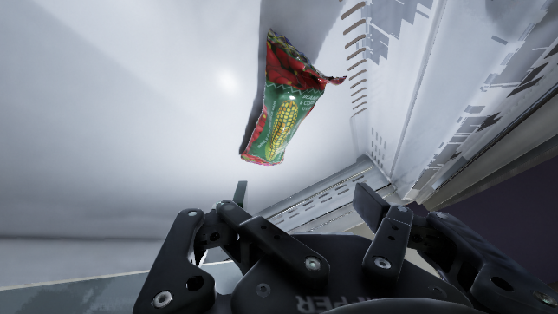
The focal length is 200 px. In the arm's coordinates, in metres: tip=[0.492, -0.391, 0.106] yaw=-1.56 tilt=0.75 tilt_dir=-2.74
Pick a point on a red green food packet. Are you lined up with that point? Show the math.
Red green food packet: at (291, 75)
Spot straight below the gripper: (268, 122)
Offset right in the image ~ 0.017 m
Offset up in the image ~ 0.053 m
Image right, in the arm's axes = (cos(yaw), sin(yaw)) = (cos(-1.56), sin(-1.56)) = (0.011, -1.000)
Image up, in the arm's axes = (-sin(yaw), cos(yaw)) = (1.000, 0.011)
Move = offset right * image right + offset up * image up = 0.017 * (0.011, -1.000) + 0.053 * (1.000, 0.011) = (0.053, -0.016) m
New position = tip + move = (0.492, -0.391) + (0.053, -0.016) = (0.545, -0.407) m
Distance to move = sqrt(0.053**2 + (-0.016)**2) = 0.055 m
Lined up (within 0.02 m)? 0.055 >= 0.02, so no
